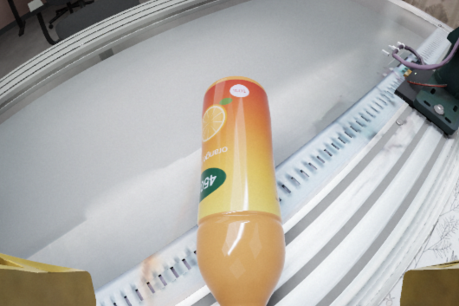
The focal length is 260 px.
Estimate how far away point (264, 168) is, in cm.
17.3
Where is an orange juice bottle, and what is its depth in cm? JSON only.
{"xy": [250, 205], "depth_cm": 15.0}
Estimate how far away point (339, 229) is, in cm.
19.6
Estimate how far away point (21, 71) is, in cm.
36.5
